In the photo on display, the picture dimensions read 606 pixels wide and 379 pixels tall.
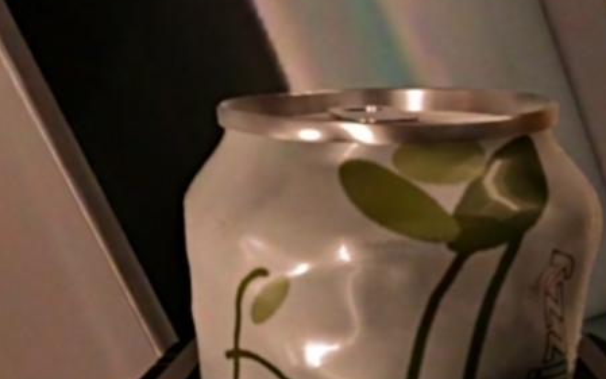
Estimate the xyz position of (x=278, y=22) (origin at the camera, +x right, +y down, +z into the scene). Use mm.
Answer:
(-14, -103, 418)

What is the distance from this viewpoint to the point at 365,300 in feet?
0.27

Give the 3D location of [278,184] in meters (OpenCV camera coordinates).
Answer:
(-0.003, -0.001, 0.089)

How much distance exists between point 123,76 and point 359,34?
151mm

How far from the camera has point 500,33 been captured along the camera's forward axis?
0.40 metres

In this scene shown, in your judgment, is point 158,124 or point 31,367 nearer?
point 31,367

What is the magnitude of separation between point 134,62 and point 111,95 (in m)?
0.03

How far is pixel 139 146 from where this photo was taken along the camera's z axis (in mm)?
442

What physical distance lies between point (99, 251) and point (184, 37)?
239 mm

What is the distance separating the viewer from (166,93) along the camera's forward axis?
43.4 cm

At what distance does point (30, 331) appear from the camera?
224 millimetres

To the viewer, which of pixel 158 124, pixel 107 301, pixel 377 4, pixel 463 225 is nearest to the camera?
pixel 463 225

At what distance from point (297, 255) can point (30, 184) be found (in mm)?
155

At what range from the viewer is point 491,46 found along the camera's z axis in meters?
0.41

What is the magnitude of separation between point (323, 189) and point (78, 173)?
6.00 inches

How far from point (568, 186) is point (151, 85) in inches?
14.68

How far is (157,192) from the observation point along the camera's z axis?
44.7cm

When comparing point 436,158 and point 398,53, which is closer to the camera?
point 436,158

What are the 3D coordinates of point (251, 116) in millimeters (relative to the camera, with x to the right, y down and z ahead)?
(-7, -10, 93)

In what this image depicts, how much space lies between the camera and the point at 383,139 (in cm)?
8.4

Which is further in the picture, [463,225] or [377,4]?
[377,4]

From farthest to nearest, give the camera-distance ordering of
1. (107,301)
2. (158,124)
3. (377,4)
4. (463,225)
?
(158,124)
(377,4)
(107,301)
(463,225)

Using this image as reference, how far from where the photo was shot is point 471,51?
0.41 m
